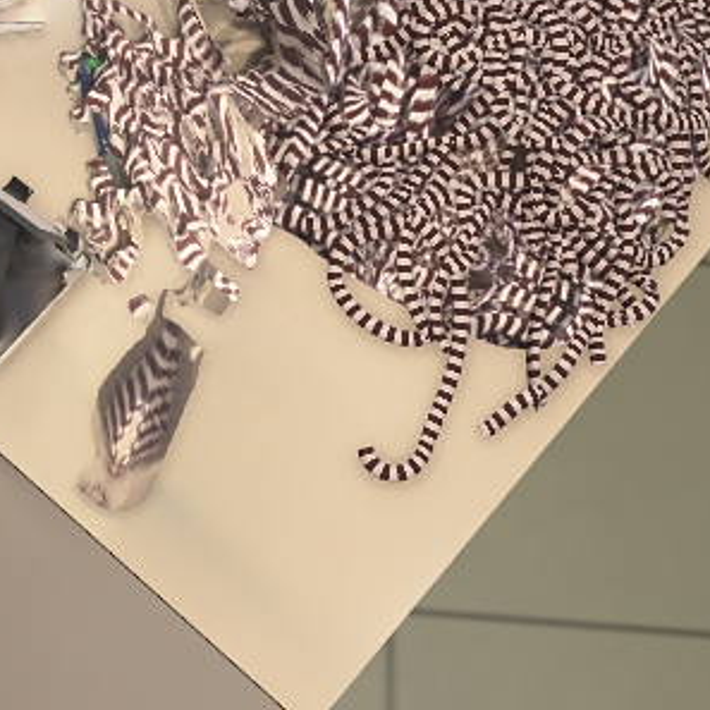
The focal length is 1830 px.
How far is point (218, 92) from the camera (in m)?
1.345
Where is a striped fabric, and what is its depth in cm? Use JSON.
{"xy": [127, 460], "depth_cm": 124.7}
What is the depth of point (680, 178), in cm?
135.2
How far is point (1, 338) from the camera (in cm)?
127.2
